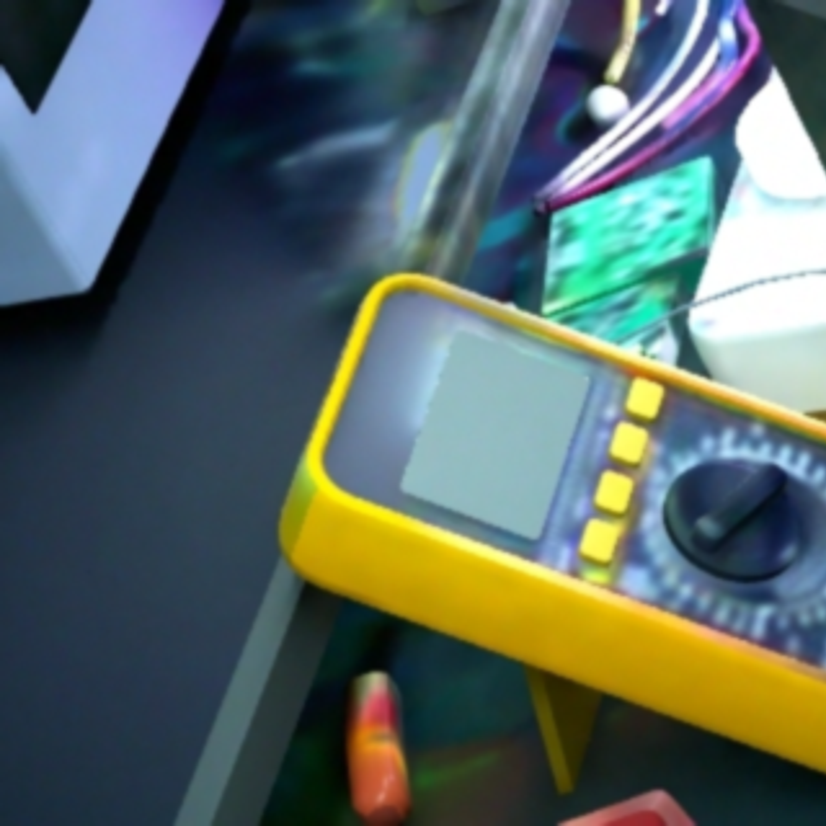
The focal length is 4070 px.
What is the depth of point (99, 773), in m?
1.012
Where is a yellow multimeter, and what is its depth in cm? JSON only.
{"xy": [649, 571], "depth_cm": 99.6}
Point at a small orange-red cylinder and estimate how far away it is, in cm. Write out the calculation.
Pixel: (385, 778)
Edge pixels: (346, 753), (405, 747)
Size in the image = √((405 − 346)² + (753 − 747)²) = 59 px
Physical size ≈ 1.6 cm
Depth = focal length × physical size ÷ size in the image = 4070 × 1.6 ÷ 59 = 110.4 cm
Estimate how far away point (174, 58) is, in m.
1.189
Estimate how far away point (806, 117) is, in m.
1.005
